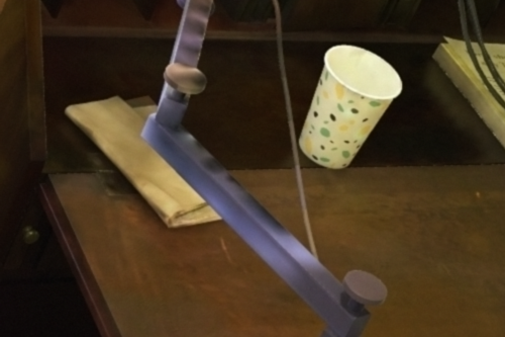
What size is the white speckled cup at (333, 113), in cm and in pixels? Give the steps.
True size ~ 13.1 cm
Edge pixels: (305, 153), (376, 54)
Apparent size = sqrt((376 - 305)**2 + (153 - 54)**2) = 122 px
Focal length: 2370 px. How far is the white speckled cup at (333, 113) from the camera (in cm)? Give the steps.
Distance from the camera = focal length * true size / apparent size = 2370 * 13.1 / 122 = 254.5 cm
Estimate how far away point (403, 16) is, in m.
2.832
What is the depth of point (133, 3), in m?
2.643
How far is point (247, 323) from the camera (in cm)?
231.2
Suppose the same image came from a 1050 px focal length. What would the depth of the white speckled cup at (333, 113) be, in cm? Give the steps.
Distance from the camera = focal length * true size / apparent size = 1050 * 13.1 / 122 = 112.7 cm
